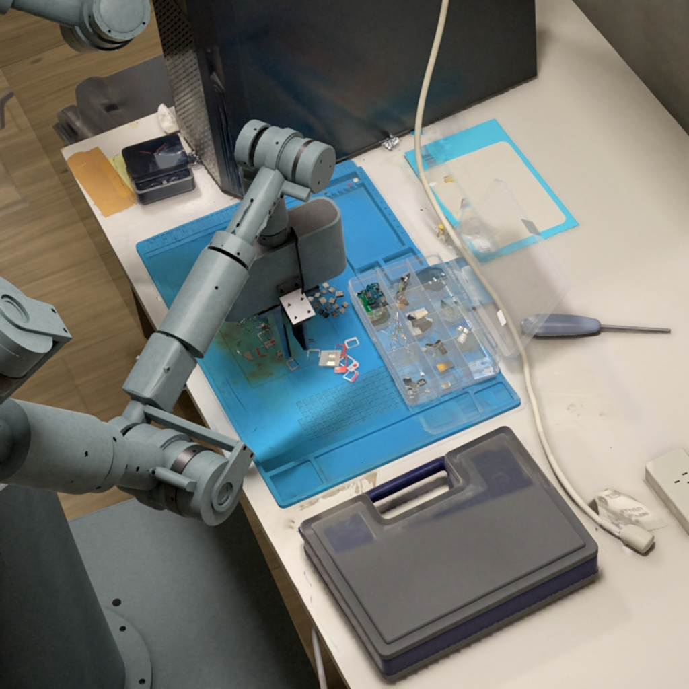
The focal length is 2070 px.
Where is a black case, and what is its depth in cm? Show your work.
Location: (139, 164)
Endpoints: (128, 178), (189, 159)
Size in pixels = sqrt((189 - 128)**2 + (178 - 159)**2) = 64 px
Real size ~ 7.9 cm
Distance = focal length * real size / size in pixels = 2070 * 7.9 / 64 = 255.5 cm
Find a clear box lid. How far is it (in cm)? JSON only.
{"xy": [483, 241], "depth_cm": 238.2}
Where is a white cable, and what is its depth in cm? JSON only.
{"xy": [638, 540], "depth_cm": 215.1}
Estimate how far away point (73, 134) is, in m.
3.146
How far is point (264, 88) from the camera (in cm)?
244.0
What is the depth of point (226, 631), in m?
2.682
